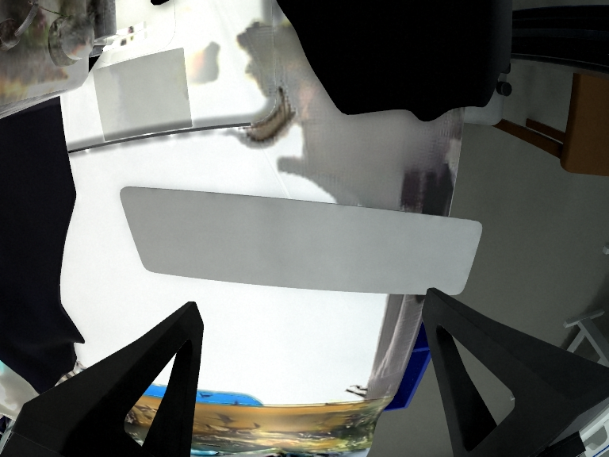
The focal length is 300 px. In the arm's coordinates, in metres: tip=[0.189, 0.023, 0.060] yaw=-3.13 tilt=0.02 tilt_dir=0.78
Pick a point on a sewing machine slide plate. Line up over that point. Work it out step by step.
Sewing machine slide plate: pixel (146, 82)
Spot straight below the gripper: (306, 195)
Error right in the image ≈ -0.098 m
Error up in the image ≈ 0.088 m
Image right, in the arm's axes = (cos(yaw), sin(yaw)) = (cos(-3.13), sin(-3.13)) = (-1.000, -0.012)
Image up, in the arm's axes = (-sin(yaw), cos(yaw)) = (0.012, -1.000)
Move = error right × image right + error up × image up = -0.098 × (-1.000, -0.012) + 0.088 × (0.012, -1.000) = (0.099, -0.087) m
Target = tip + move = (0.189, 0.023) + (0.099, -0.087) = (0.288, -0.064) m
Length of the move = √(0.099² + (-0.087)²) = 0.132 m
Lined up before moving (within 0.02 m)? 0.132 ≥ 0.02, so no
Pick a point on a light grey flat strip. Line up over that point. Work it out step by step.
Light grey flat strip: pixel (410, 254)
Spot straight below the gripper: (306, 195)
Error right in the image ≈ 0.079 m
Error up in the image ≈ -0.052 m
Image right, in the arm's axes = (cos(yaw), sin(yaw)) = (cos(-3.13), sin(-3.13)) = (-1.000, -0.012)
Image up, in the arm's axes = (-sin(yaw), cos(yaw)) = (0.012, -1.000)
Move = error right × image right + error up × image up = 0.079 × (-1.000, -0.012) + (-0.052) × (0.012, -1.000) = (-0.080, 0.051) m
Target = tip + move = (0.189, 0.023) + (-0.080, 0.051) = (0.109, 0.074) m
Length of the move = √((-0.080)² + 0.051²) = 0.095 m
Lined up before moving (within 0.02 m)? 0.095 ≥ 0.02, so no
